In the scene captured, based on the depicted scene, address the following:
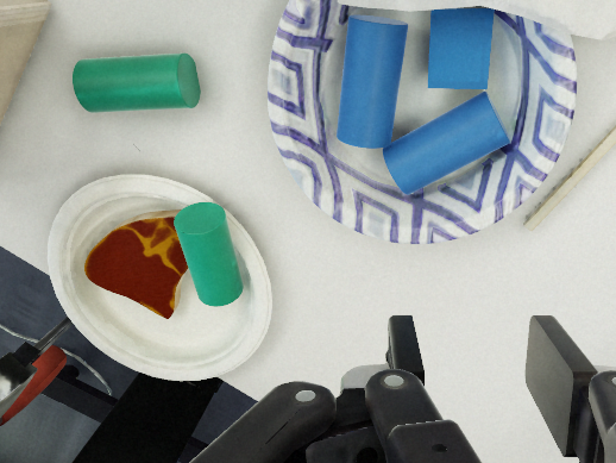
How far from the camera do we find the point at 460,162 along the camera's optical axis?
29.6 cm

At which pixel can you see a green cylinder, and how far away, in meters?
(113, 91), 0.327 meters

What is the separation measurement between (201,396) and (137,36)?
0.33 metres

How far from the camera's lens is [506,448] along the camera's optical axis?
40.1 centimetres

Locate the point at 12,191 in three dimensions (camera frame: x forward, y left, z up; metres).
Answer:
(0.401, 0.191, 0.025)

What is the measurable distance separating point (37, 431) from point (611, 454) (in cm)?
182.3

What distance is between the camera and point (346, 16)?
298 millimetres

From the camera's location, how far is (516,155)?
29.3 cm

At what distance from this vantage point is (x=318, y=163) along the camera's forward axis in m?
0.31

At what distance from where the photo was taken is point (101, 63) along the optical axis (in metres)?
0.33

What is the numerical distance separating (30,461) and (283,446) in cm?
190.0

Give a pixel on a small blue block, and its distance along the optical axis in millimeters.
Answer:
[469, 42], 280 millimeters

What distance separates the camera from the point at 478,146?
0.29 m

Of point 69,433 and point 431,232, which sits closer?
point 431,232

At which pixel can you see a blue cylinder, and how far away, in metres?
(374, 81), 0.287 metres

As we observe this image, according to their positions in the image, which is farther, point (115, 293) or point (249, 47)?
point (115, 293)

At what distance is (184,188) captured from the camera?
1.165 ft

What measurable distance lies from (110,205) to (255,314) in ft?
0.37

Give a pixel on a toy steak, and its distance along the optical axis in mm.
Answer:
(154, 251), 378 mm

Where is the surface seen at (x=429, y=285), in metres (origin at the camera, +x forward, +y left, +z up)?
(0.361, -0.078, -0.034)
